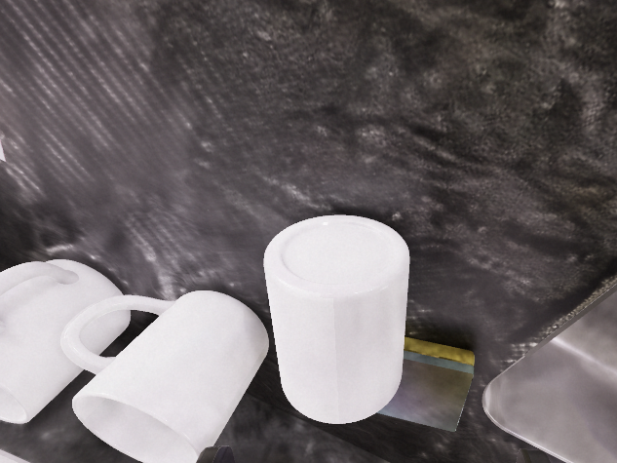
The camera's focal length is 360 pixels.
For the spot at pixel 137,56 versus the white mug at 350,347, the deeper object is the spot at pixel 137,56.
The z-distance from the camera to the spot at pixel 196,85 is 19.3cm.
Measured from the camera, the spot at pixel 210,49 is 18.0cm away.
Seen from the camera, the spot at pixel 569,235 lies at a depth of 14.9cm.
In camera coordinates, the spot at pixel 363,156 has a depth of 17.4cm.
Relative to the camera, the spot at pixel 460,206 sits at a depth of 16.5cm.
